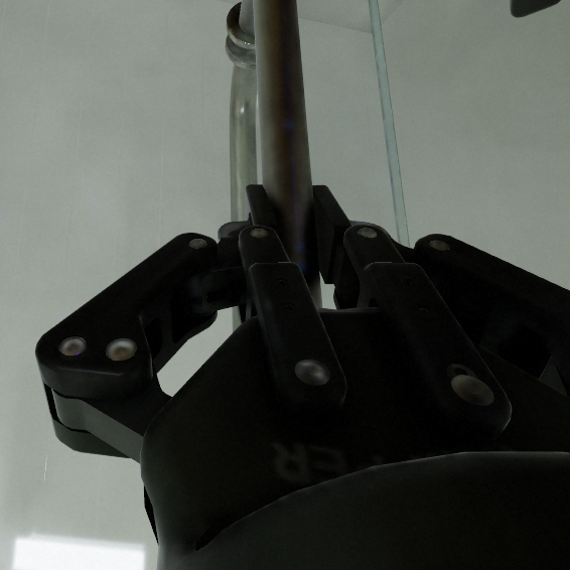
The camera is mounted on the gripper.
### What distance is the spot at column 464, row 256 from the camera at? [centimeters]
12.7 centimeters.

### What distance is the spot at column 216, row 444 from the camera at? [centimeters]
7.3 centimeters.

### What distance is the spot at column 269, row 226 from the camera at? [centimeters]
13.6 centimeters.

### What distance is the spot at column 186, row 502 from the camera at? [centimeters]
6.5 centimeters.

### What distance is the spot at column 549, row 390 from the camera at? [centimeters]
9.4 centimeters.

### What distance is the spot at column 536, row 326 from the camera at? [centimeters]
11.5 centimeters.

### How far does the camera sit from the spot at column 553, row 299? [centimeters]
11.4 centimeters.

